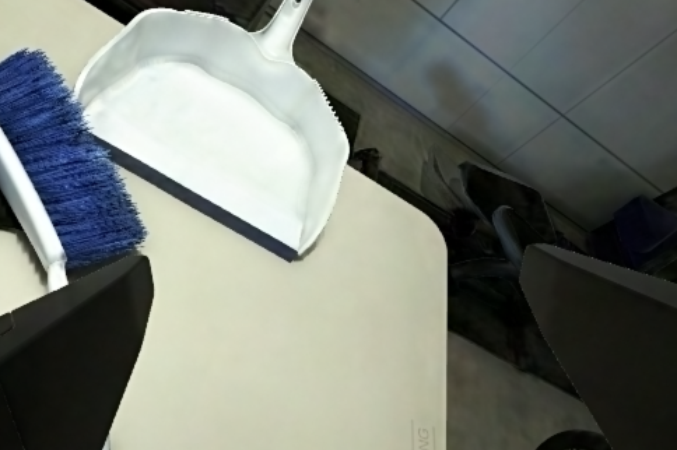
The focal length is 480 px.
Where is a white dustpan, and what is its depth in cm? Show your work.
Pixel: (200, 134)
Opposite edges: (125, 26), (348, 153)
Size in the image = sqrt((348 - 125)^2 + (153 - 26)^2) = 257 px
Real size ≈ 24.7 cm
Distance = focal length * real size / size in the image = 480 * 24.7 / 257 = 46.1 cm
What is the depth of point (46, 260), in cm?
31.3
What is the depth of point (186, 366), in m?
0.355
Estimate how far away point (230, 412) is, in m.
0.355
